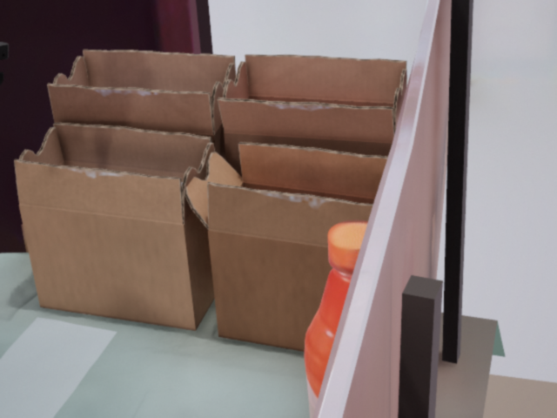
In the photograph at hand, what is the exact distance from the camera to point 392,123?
1.140 m

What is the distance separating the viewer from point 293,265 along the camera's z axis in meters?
1.089

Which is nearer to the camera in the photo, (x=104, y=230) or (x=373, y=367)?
(x=373, y=367)

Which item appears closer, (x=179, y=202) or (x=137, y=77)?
(x=179, y=202)

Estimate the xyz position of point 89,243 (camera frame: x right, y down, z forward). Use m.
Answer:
(-0.211, 0.038, 1.167)

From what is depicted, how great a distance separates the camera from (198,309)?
3.904 ft

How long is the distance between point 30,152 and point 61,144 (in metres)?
0.066

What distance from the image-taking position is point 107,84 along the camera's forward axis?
52.05 inches

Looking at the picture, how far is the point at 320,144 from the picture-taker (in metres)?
1.186

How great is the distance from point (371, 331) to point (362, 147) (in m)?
0.568

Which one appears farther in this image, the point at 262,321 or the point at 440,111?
the point at 262,321

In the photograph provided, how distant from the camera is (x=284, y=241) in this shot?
1078 mm

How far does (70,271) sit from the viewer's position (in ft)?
3.928

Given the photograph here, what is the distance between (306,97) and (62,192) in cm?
32.4

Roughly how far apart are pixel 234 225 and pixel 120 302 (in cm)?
19.7

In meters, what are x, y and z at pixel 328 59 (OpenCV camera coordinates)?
(0.060, -0.179, 1.251)

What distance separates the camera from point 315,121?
1.162 metres

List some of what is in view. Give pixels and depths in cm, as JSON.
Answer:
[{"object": "brown box", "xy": [78, 201], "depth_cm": 114.2}]
